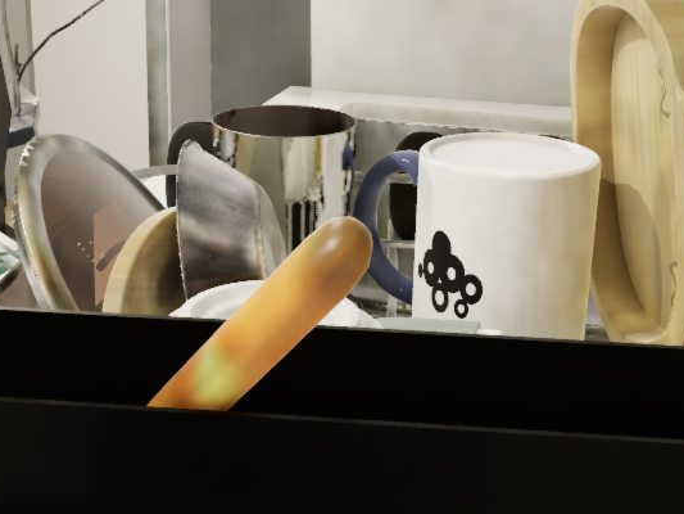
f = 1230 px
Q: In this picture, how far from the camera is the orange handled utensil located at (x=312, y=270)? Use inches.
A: 10.1
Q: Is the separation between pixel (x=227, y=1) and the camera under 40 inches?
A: no
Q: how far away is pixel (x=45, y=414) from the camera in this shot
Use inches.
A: 11.2
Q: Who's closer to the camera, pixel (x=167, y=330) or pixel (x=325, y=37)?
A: pixel (x=167, y=330)
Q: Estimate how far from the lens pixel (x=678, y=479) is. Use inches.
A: 10.9
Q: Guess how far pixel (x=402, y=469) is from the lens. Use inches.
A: 11.1
